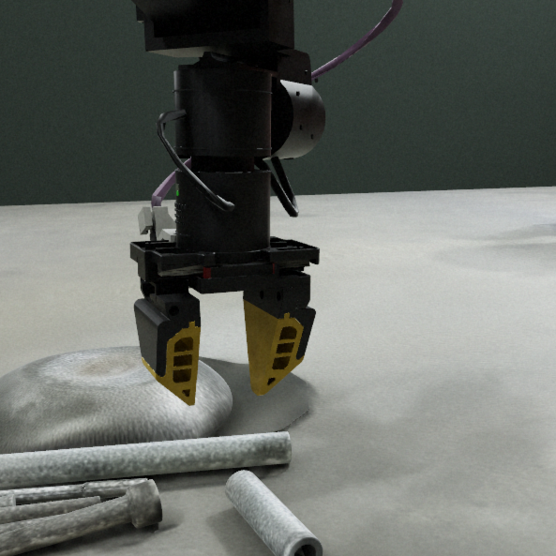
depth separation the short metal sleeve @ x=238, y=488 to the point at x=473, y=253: 40.6 inches
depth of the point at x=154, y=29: 16.1 inches
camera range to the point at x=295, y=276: 17.2 inches
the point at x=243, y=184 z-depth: 15.8 inches
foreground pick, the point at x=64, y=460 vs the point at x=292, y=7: the point at x=292, y=7
